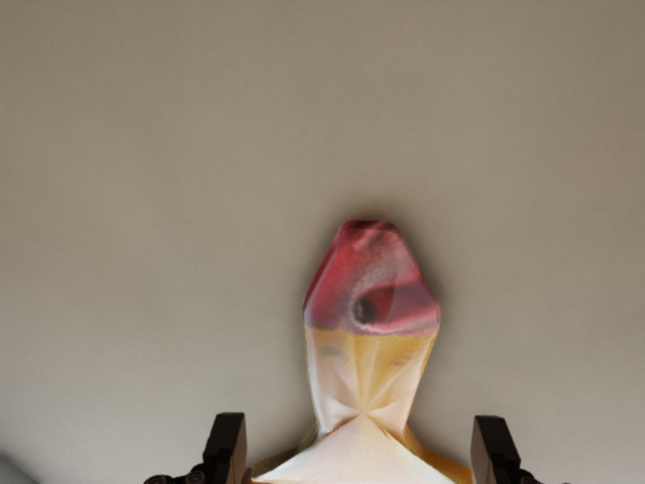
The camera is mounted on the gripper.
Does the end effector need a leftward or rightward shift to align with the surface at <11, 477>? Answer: Left
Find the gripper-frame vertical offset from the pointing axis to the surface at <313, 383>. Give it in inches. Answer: Up 0.5 in
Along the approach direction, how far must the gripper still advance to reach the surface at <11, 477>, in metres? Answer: 0.041 m
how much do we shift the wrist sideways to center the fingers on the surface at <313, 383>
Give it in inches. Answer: Left 0.5 in
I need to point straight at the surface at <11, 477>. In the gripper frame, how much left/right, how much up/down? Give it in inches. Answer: Left 5.7 in, down 2.6 in
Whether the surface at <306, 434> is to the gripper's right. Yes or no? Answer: No
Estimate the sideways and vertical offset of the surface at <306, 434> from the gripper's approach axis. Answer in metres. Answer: Left 0.018 m, down 0.029 m
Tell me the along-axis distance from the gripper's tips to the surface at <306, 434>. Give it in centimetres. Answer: 3.1 cm
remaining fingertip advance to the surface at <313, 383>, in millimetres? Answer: 8 mm
